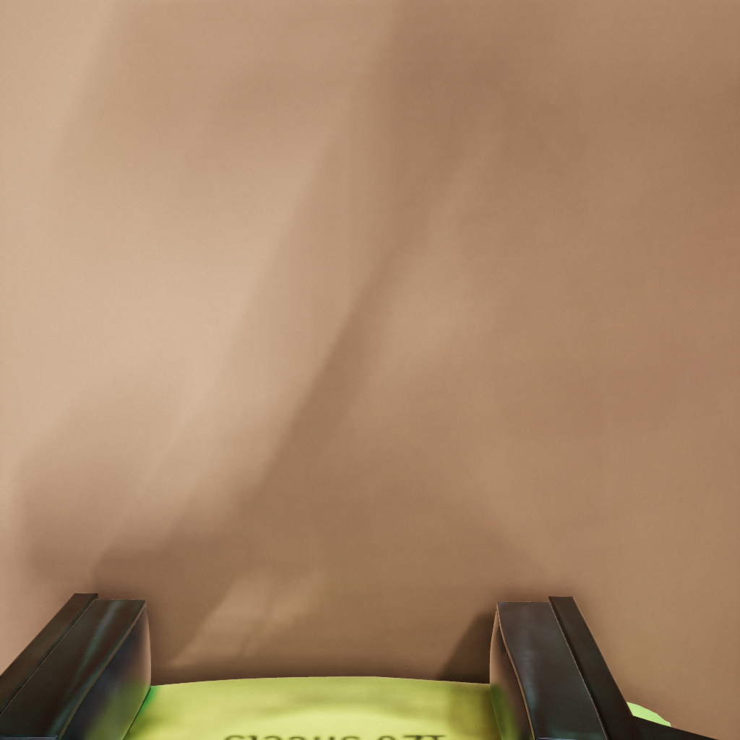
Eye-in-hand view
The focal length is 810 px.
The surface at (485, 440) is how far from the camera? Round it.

0.16 m

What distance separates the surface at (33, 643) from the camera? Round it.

0.14 m

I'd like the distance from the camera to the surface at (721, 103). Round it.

0.14 m

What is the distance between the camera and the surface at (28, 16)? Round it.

0.14 m

